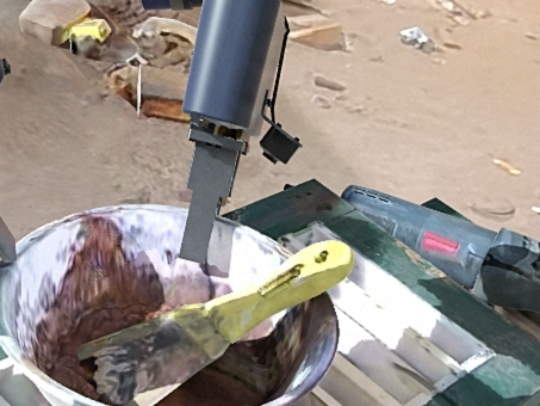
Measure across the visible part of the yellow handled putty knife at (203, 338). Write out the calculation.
Physical size ≈ 17.8 cm
Opposite edges: (94, 386), (345, 277)
Apparent size = √((345 − 94)² + (386 − 277)²) = 274 px
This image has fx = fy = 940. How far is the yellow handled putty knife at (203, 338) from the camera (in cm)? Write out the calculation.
Distance from the camera = focal length × physical size / apparent size = 940 × 17.8 / 274 = 61.1 cm
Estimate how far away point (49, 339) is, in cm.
62.1
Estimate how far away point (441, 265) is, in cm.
96.6
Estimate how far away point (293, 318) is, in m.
0.645
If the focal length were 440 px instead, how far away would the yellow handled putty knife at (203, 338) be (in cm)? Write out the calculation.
Distance from the camera = focal length × physical size / apparent size = 440 × 17.8 / 274 = 28.6 cm
